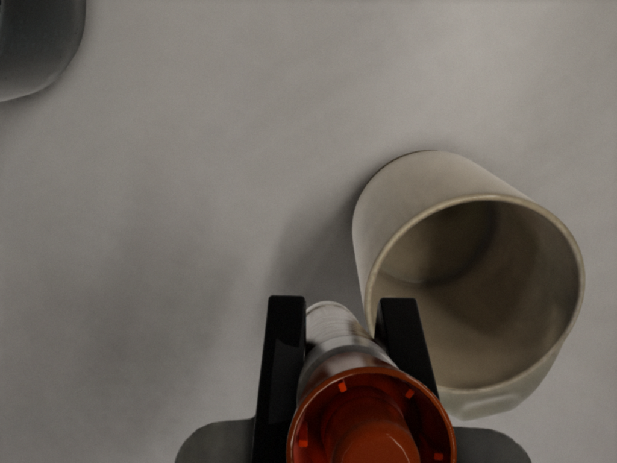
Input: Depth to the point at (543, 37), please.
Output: 27.4 centimetres.
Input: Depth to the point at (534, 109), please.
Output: 28.4 centimetres.
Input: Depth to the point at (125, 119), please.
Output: 28.9 centimetres.
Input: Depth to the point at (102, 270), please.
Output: 31.4 centimetres.
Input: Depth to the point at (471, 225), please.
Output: 30.0 centimetres.
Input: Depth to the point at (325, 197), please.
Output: 30.0 centimetres.
